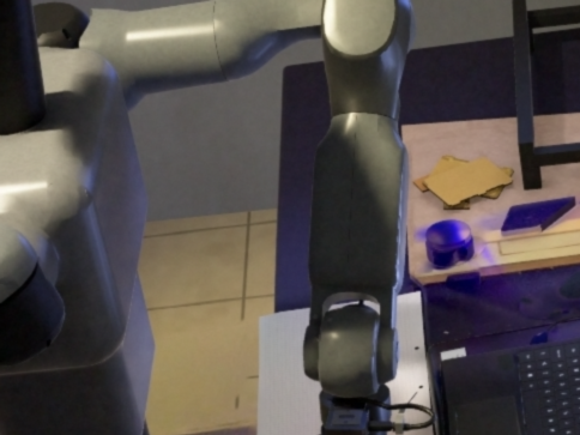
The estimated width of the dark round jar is 6 cm.
